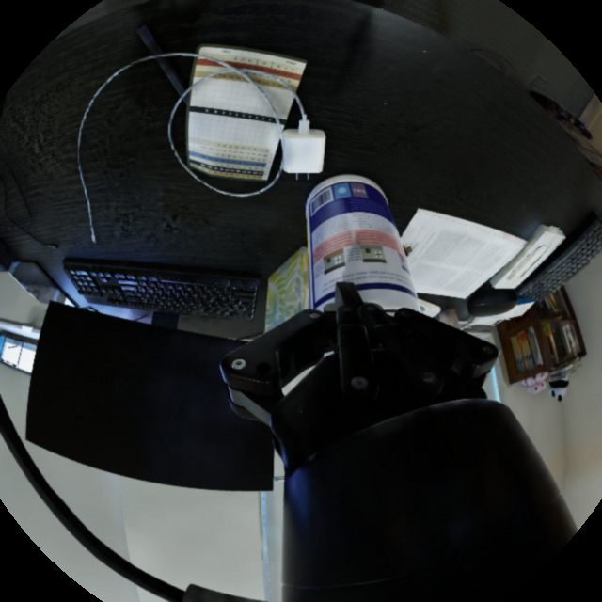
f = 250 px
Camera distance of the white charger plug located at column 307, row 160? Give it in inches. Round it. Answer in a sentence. From the look of it, the white charger plug located at column 307, row 160 is 9 in from the camera.
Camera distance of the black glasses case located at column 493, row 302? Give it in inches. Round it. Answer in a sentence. From the look of it, the black glasses case located at column 493, row 302 is 20 in from the camera.
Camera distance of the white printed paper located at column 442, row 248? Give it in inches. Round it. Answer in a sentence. From the look of it, the white printed paper located at column 442, row 248 is 15 in from the camera.
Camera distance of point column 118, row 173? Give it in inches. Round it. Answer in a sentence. From the look of it, point column 118, row 173 is 9 in from the camera.
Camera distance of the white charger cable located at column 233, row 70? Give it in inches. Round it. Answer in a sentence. From the look of it, the white charger cable located at column 233, row 70 is 5 in from the camera.
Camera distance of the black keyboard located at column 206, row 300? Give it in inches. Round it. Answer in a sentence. From the look of it, the black keyboard located at column 206, row 300 is 18 in from the camera.
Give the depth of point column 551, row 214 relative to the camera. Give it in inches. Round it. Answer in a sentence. In camera coordinates, point column 551, row 214 has a depth of 11 in.
